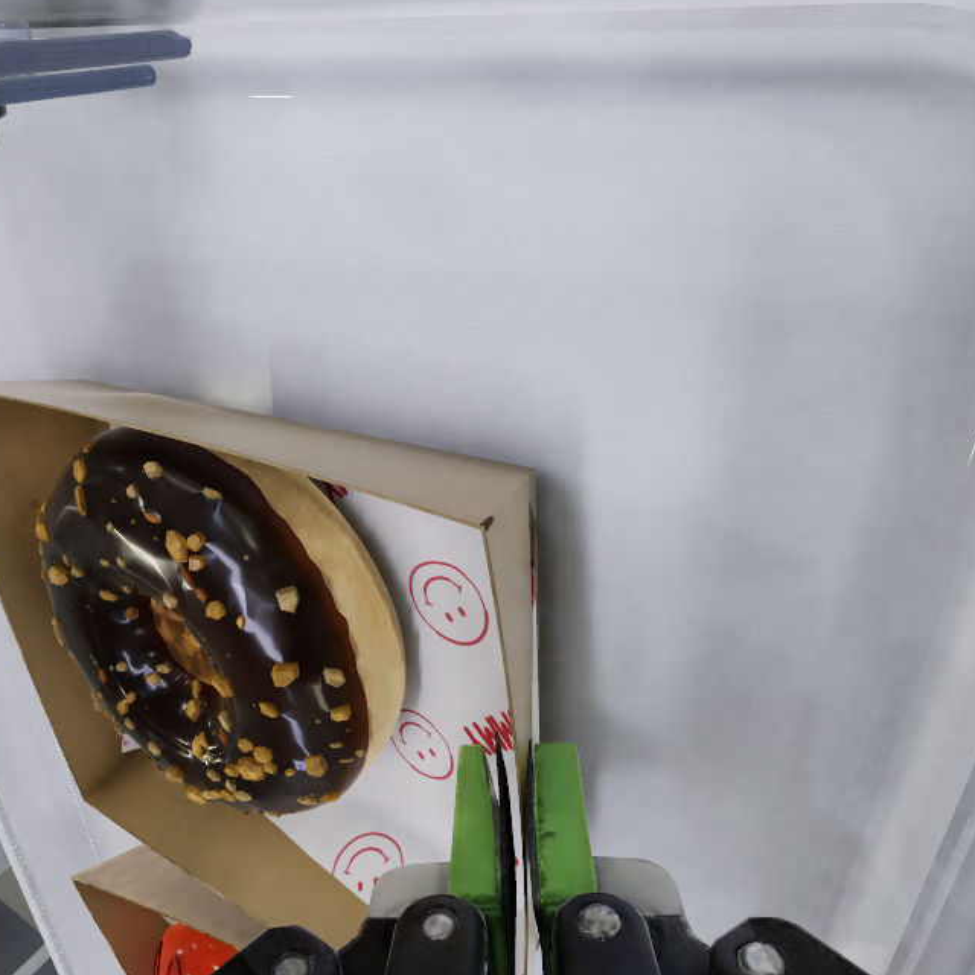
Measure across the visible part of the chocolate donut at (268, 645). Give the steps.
True size ≈ 8.5 cm
Opposite edges: (68, 461), (371, 764)
Size in the image = √((371 - 68)² + (764 - 461)²) = 429 px
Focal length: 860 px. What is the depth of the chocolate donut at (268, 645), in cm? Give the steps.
Depth = focal length · true size / size in the image = 860 · 8.5 / 429 = 17.0 cm
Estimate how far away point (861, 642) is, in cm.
12.7
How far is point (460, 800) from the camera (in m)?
0.137
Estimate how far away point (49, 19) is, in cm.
13.0
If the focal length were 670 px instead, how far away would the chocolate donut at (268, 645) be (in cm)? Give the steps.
Depth = focal length · true size / size in the image = 670 · 8.5 / 429 = 13.3 cm
